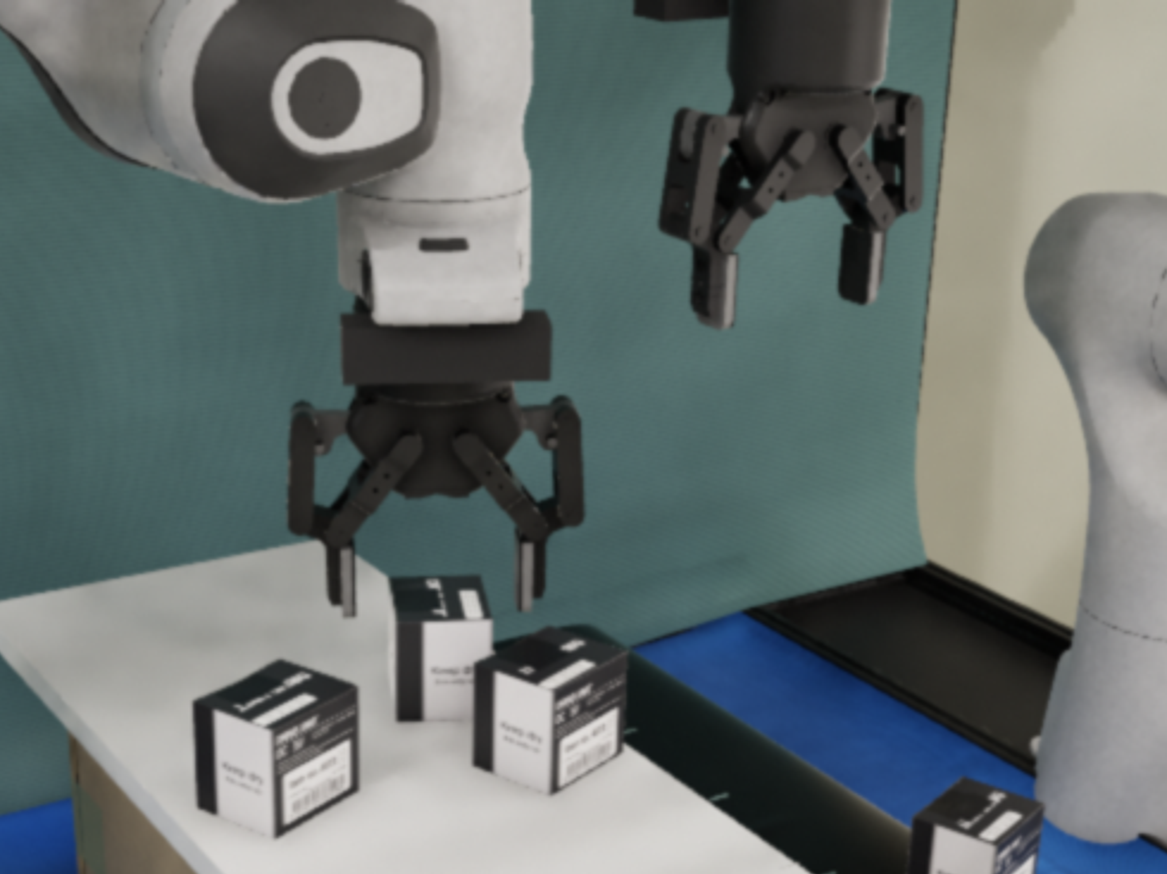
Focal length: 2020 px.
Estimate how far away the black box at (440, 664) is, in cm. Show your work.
Real size ≈ 7.6 cm
Edge pixels: (440, 576), (440, 721)
Size in the image = 721 − 576 = 145 px
Depth = focal length × real size ÷ size in the image = 2020 × 7.6 ÷ 145 = 105.9 cm
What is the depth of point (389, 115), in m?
0.826
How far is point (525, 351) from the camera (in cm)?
87.0
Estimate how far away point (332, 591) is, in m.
0.977
